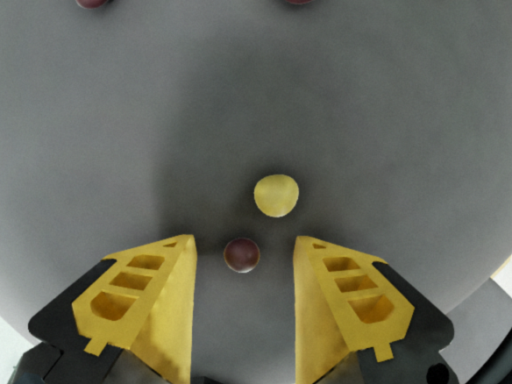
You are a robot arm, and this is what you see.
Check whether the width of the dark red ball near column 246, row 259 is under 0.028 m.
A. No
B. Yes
B.
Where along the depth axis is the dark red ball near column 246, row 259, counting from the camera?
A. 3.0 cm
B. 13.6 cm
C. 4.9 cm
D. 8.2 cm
D.
